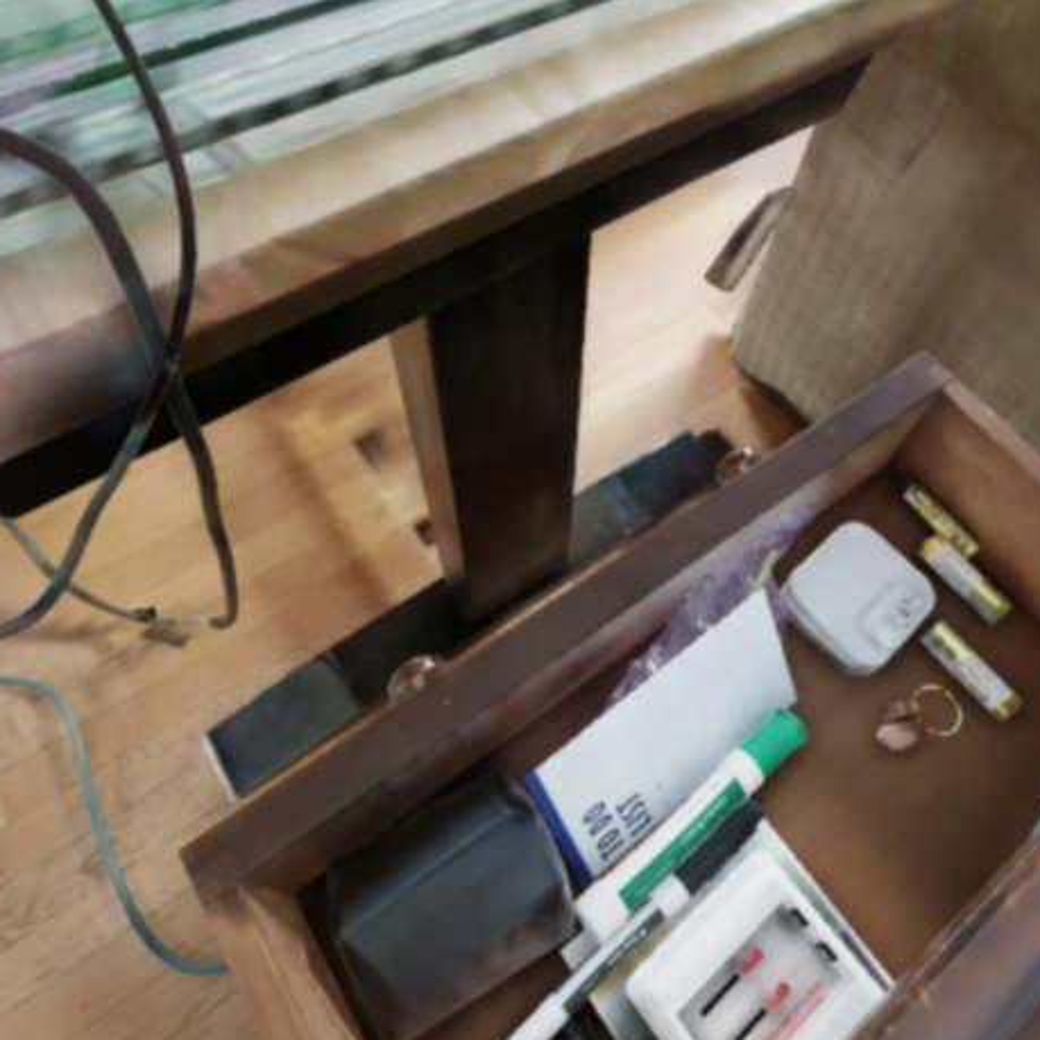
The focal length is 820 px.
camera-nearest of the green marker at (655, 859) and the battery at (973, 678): green marker
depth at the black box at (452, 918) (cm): 29.6
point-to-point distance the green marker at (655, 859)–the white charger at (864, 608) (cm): 15.0
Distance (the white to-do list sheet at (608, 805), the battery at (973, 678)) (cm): 18.1
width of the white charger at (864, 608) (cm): 5.7
